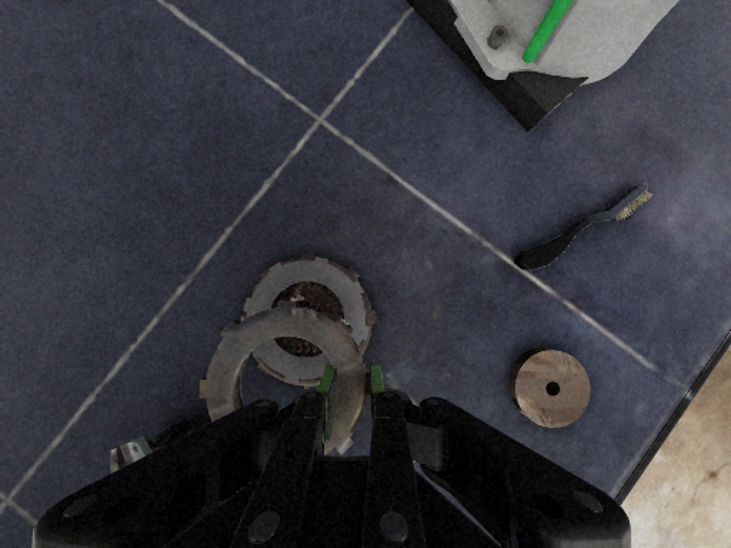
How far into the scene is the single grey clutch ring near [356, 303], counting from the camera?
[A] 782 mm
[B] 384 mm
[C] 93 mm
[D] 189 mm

D

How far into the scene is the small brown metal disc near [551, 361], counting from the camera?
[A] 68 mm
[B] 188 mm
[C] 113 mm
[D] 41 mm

B

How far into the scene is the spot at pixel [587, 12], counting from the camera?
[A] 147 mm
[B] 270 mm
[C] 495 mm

A

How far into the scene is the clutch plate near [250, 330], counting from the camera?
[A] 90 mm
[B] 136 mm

B

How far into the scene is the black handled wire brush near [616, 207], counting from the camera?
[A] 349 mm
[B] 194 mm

B

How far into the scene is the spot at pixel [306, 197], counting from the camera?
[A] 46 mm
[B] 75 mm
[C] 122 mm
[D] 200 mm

D

